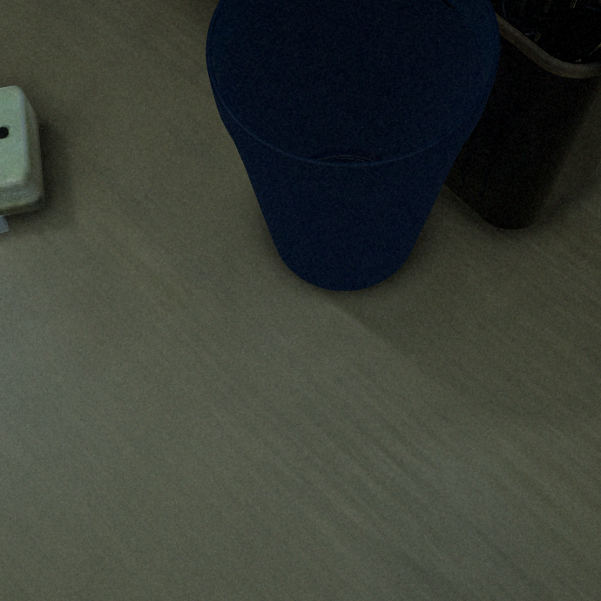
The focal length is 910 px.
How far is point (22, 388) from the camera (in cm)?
36.0
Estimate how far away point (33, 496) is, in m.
0.34
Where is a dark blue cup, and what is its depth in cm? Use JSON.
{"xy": [290, 77], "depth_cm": 33.1}
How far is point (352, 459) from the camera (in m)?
0.34
